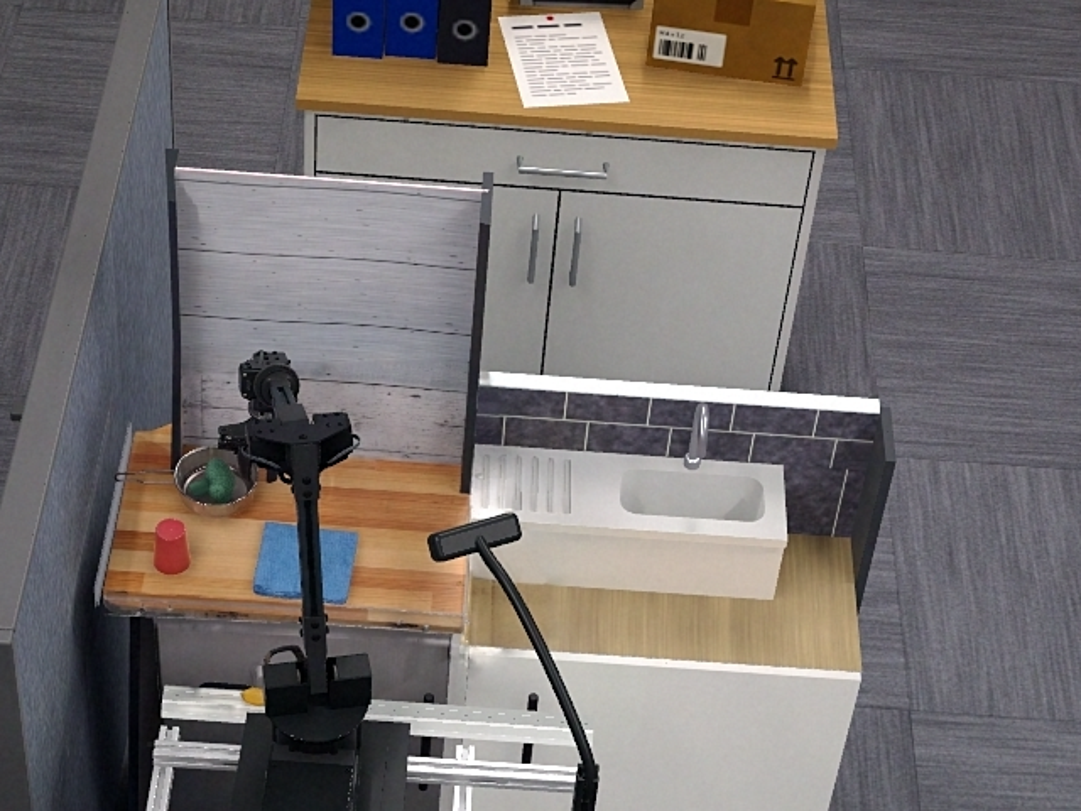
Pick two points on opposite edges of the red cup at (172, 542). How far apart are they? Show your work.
Real size ~ 6.2 cm
Edges: (172, 519), (172, 574)
Apparent size = 574 - 519 = 55 px
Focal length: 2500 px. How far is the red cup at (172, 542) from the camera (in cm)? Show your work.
Depth = focal length * real size / apparent size = 2500 * 6.2 / 55 = 281.8 cm
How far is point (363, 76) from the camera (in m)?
3.43
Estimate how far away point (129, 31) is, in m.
3.10
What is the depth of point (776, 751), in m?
2.99
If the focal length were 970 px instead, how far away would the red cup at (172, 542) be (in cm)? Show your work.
Depth = focal length * real size / apparent size = 970 * 6.2 / 55 = 109.3 cm
